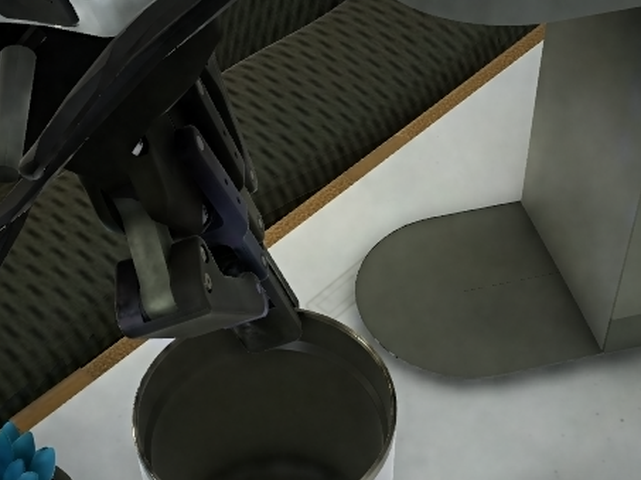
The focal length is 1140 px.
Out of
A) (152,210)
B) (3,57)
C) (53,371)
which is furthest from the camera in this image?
(53,371)

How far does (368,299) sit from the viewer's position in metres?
0.55

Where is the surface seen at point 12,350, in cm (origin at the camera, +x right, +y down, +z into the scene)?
(-16.8, 6.0, 62.0)

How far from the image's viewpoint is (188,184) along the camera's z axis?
33.6 centimetres

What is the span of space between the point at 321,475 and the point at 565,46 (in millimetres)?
214

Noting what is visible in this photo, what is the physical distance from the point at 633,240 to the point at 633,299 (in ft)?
0.13

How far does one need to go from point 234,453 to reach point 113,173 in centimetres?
18.8

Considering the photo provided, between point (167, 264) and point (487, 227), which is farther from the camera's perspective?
point (487, 227)

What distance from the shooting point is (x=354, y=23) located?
81.8 cm

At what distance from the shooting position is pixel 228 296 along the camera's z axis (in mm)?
330

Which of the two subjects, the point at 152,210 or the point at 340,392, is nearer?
the point at 152,210

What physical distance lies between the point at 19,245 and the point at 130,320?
0.37 metres

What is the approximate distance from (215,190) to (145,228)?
33mm

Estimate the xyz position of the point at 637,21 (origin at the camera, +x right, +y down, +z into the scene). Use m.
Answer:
(0.119, -0.082, 0.433)

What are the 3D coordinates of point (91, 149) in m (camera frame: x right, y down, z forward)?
(-0.061, -0.024, 0.303)

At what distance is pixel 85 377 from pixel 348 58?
0.32m

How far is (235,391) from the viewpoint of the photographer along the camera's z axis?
1.430 feet

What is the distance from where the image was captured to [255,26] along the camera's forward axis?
94.6 centimetres

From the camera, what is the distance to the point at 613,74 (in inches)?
18.19

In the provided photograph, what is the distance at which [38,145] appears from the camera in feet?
0.66

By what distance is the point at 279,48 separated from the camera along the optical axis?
0.79 m

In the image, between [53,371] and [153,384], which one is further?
[53,371]

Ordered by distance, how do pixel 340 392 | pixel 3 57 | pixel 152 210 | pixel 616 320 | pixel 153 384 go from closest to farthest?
pixel 3 57, pixel 152 210, pixel 153 384, pixel 340 392, pixel 616 320
